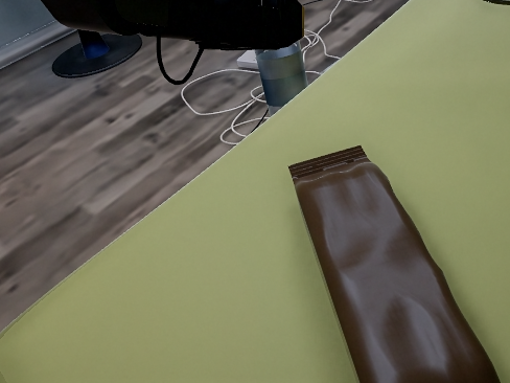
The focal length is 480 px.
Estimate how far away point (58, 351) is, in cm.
21.4
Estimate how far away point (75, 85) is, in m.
2.16
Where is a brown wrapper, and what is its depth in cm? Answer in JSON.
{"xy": [352, 217], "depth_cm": 20.4}
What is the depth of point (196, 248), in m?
0.25
